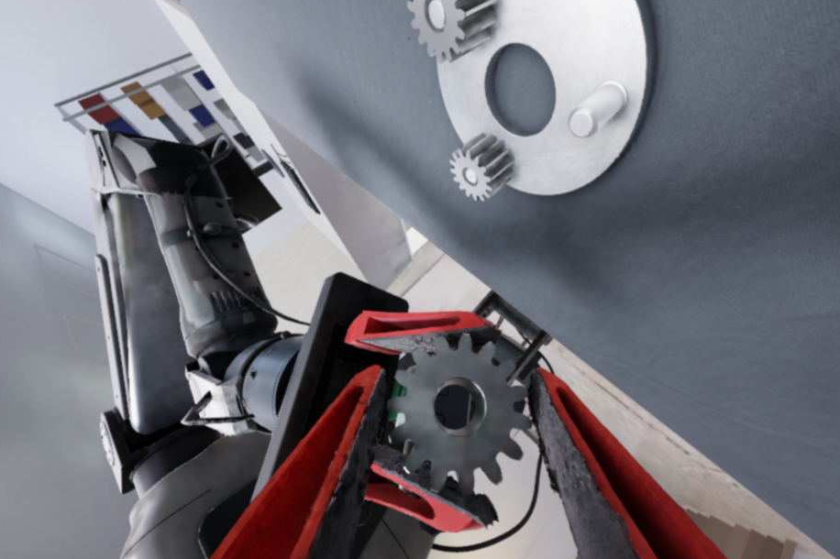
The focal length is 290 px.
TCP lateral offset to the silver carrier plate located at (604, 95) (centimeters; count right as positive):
6.8
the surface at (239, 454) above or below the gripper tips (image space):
below
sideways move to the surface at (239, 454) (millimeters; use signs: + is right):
-270
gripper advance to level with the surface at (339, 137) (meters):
0.396
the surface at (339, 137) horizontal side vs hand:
left
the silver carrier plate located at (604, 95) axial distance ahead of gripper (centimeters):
7.0
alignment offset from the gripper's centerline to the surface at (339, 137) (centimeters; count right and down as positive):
(-16.3, -10.8)
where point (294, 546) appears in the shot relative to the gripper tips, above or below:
below
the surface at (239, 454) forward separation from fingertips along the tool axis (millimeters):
190
